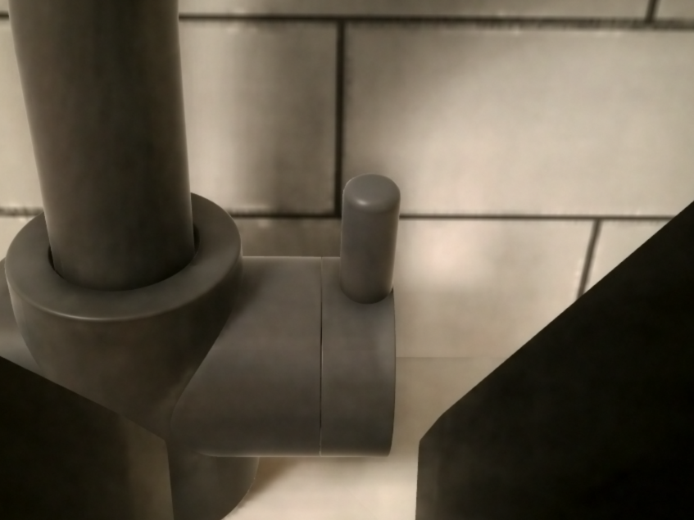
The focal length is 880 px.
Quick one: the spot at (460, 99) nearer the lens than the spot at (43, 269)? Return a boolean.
false
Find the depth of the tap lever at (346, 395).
12.8 cm or so.
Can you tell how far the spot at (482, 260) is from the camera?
The spot at (482, 260) sits about 16.8 cm away.
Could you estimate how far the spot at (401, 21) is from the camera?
Close to 14.0 cm.
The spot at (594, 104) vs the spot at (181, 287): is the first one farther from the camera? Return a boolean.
true
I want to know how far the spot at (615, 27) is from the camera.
The camera is 14.1 cm from the spot at (615, 27).
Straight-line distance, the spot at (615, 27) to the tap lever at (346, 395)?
I get 7.3 cm.
